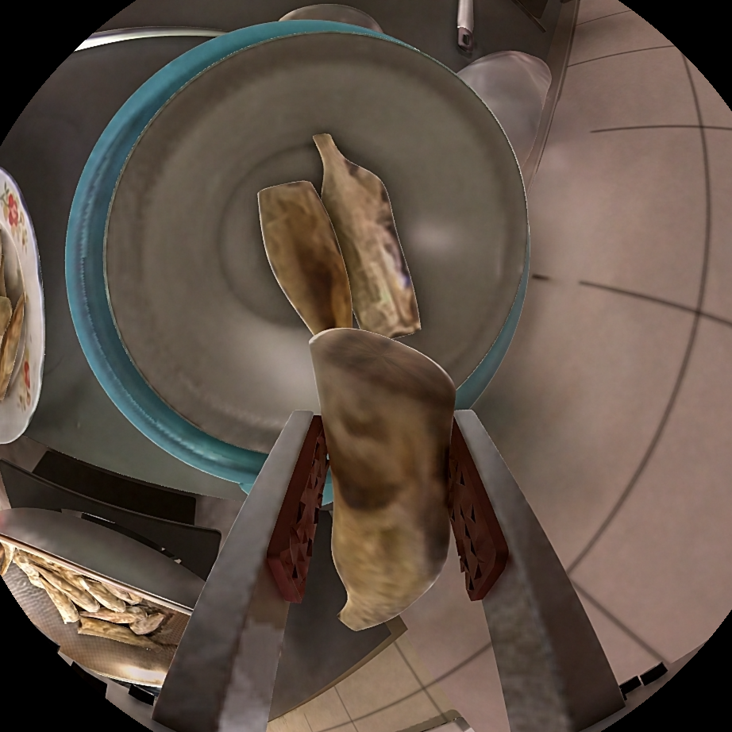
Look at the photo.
Question: the depth at pixel (x=275, y=426) in centimetres? No need to be exact.
Answer: It's roughly 13 cm from the lens.

Question: how far is the utensil at (x=459, y=39) from the food at (x=376, y=491) in real life
[centimetres] No need to be exact.
Answer: Around 36 cm.

Question: Who's closer to the camera, pixel (x=445, y=183) or pixel (x=351, y=71)?
Answer: That's pixel (x=351, y=71).

Question: Quick one: depth of the food at (x=376, y=491) in centimetres? No need to be exact.
Answer: About 6 cm.

Question: Need depth of the utensil at (x=459, y=39) from the camera. [centimetres] No need to be exact.
Answer: About 15 cm from the camera.

